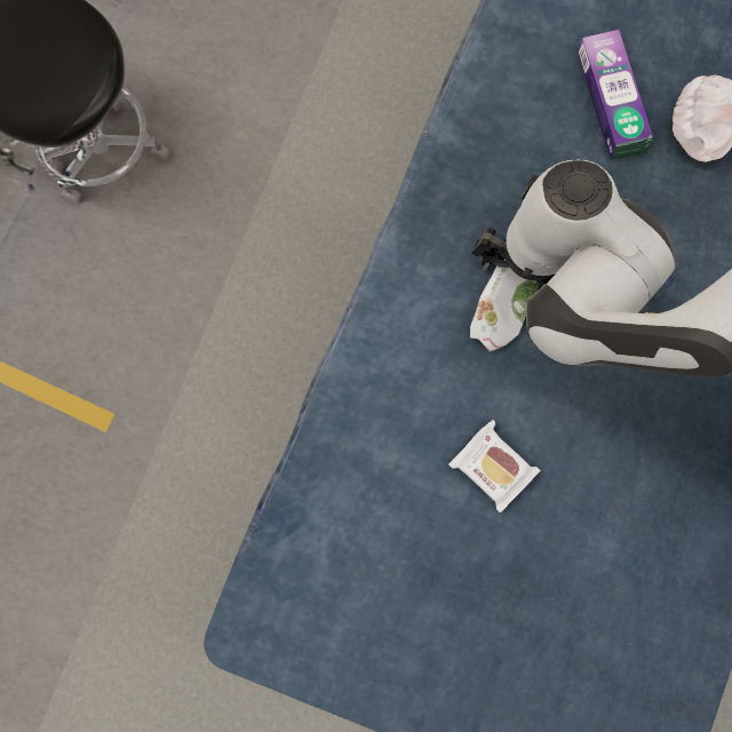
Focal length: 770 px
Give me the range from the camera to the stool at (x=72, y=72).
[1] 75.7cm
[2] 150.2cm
2
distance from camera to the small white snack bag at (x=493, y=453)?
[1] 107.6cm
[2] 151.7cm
1
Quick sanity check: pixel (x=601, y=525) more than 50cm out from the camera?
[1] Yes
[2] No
1
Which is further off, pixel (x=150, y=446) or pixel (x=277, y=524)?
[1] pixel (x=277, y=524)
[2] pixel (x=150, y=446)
2
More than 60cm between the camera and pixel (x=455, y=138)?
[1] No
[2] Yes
2
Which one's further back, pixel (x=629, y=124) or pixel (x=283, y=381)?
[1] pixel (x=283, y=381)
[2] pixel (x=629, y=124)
1
